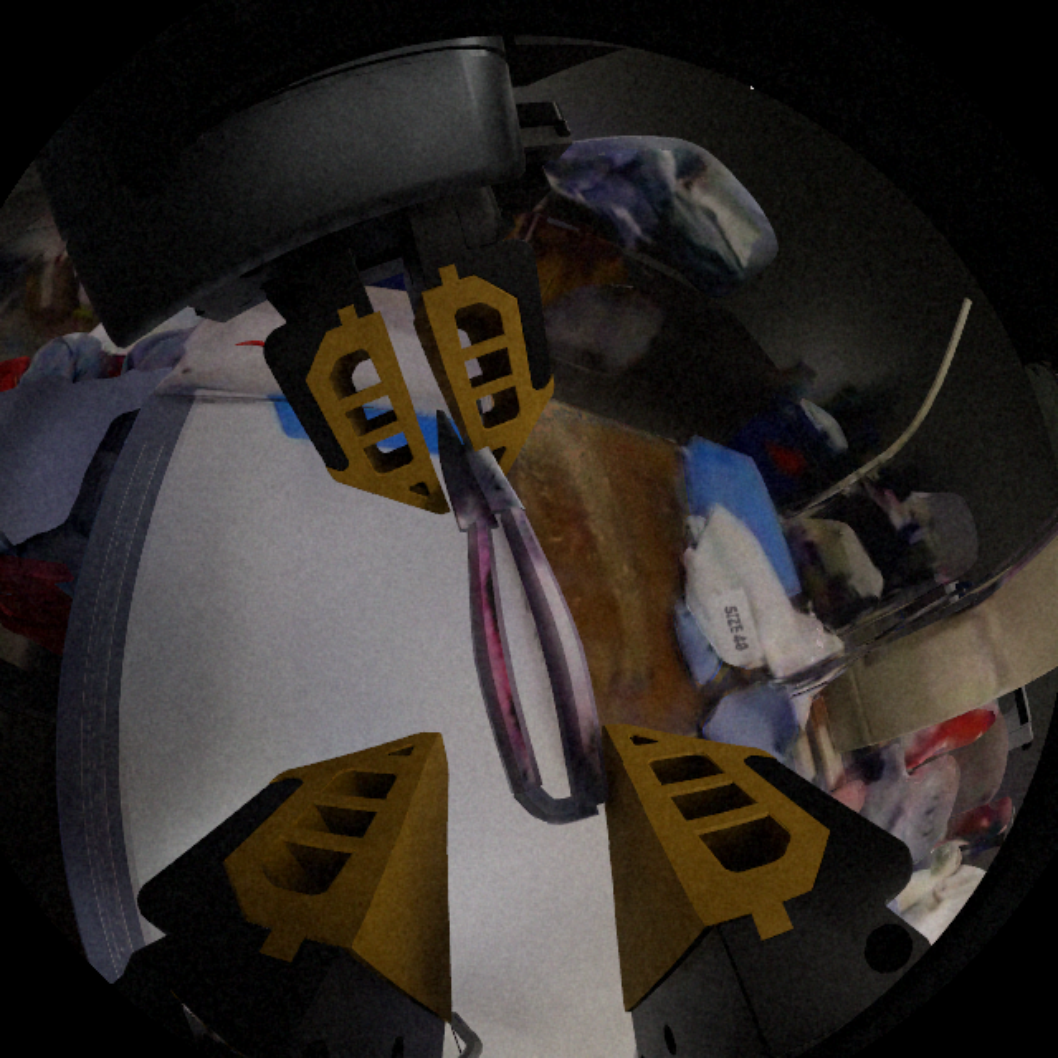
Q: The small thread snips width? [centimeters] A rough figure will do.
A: About 2cm, judging by the image.
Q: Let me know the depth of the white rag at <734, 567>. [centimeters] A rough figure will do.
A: About 52cm.
